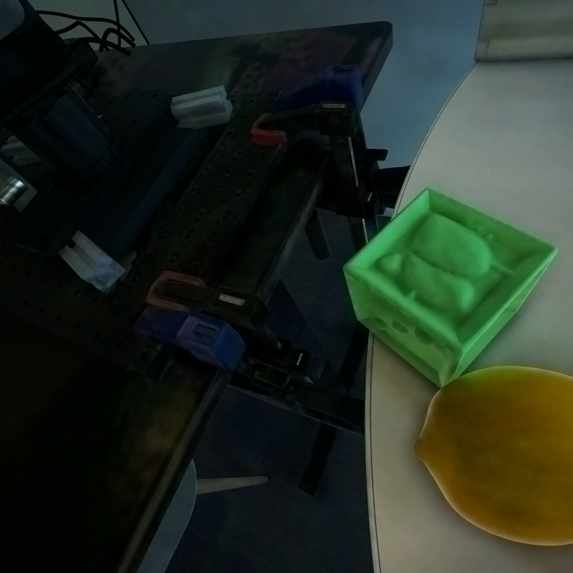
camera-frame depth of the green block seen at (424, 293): 12.8 cm
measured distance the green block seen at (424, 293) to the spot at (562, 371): 7.9 cm
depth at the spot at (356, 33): 39.9 cm
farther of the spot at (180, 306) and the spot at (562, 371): the spot at (180, 306)
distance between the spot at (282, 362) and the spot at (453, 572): 17.2 cm
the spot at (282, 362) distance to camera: 28.1 cm
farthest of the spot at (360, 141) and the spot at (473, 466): the spot at (360, 141)
